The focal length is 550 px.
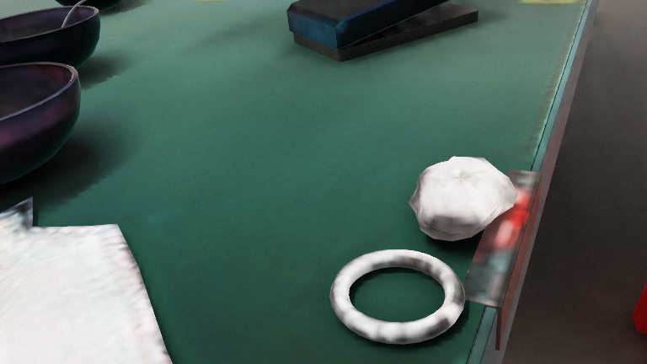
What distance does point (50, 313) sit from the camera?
137mm

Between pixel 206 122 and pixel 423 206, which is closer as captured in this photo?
pixel 423 206

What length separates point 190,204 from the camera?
18.7 cm

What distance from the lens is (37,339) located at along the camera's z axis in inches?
5.15

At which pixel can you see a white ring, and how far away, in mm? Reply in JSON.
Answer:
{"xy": [449, 278], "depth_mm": 134}

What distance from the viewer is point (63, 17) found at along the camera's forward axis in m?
0.354

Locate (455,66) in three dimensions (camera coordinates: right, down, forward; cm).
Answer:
(6.4, -5.6, 27.0)

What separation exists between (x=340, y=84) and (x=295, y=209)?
0.353ft

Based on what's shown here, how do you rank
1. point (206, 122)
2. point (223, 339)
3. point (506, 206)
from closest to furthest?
point (223, 339) → point (506, 206) → point (206, 122)

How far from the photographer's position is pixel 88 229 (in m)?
0.175

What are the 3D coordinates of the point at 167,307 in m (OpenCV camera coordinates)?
(-0.040, 0.033, 0.143)

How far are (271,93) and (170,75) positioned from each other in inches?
3.01

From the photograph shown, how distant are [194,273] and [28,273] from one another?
4.4 cm

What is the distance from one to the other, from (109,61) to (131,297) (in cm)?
24.7

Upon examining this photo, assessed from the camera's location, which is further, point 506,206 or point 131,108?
point 131,108

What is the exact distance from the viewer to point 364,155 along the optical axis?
202mm

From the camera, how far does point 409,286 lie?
0.459 ft

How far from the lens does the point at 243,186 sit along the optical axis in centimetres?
19.3
